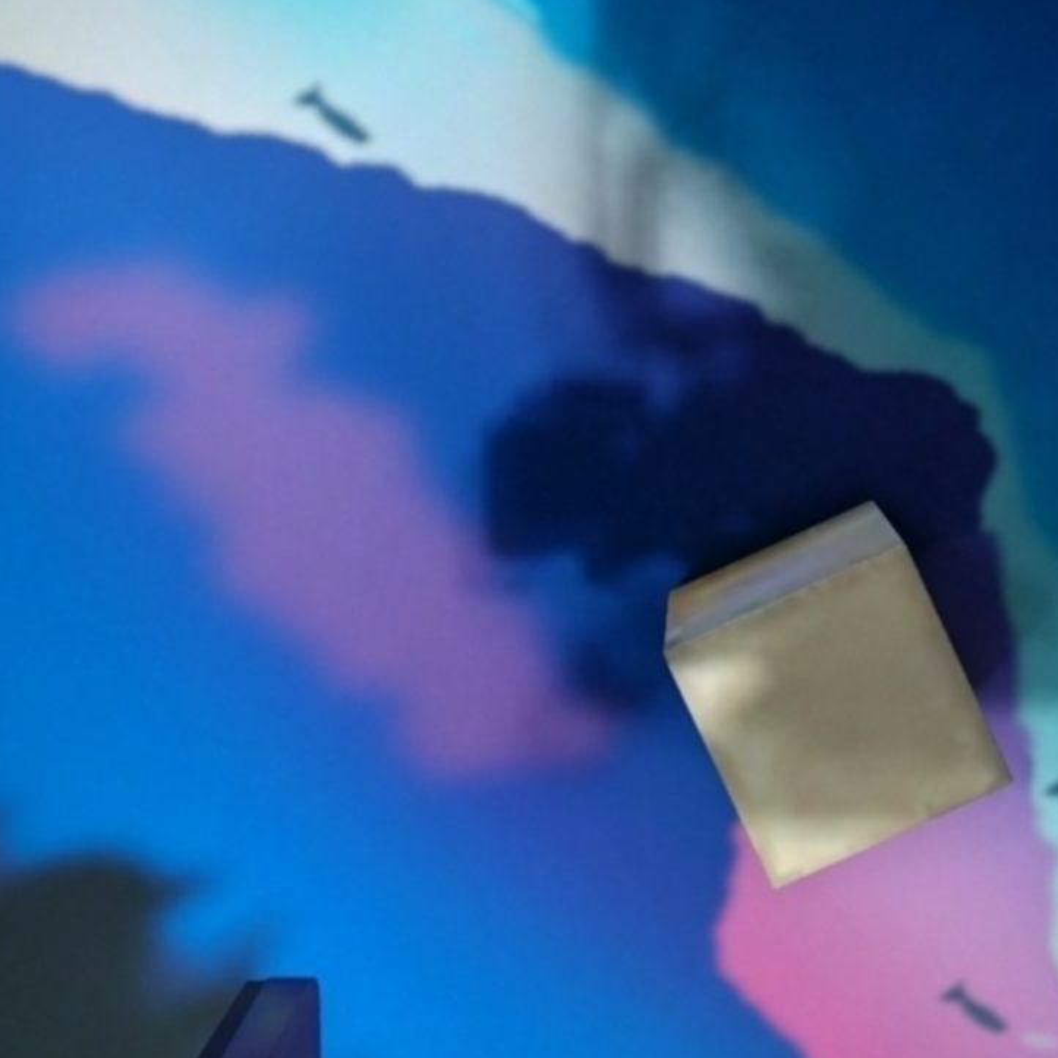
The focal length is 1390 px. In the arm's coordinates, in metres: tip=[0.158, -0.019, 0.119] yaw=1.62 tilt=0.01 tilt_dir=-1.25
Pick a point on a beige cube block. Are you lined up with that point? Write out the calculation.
Beige cube block: at (802, 648)
Where the gripper would land: (704, 733)
Gap right in the image ≈ 0.018 m
Gap up in the image ≈ 0.017 m
Image right, in the arm's axes = (cos(yaw), sin(yaw)) = (cos(1.62), sin(1.62)) = (-0.049, 0.999)
Image up, in the arm's axes = (-sin(yaw), cos(yaw)) = (-0.999, -0.049)
Move = gap right * image right + gap up * image up = 0.018 * (-0.049, 0.999) + 0.017 * (-0.999, -0.049) = (-0.018, 0.017) m
New position = tip + move = (0.158, -0.019) + (-0.018, 0.017) = (0.140, -0.002) m
Length of the move = sqrt((-0.018)^2 + 0.017^2) = 0.025 m
Lined up (within 0.02 m)? 0.025 >= 0.02, so no
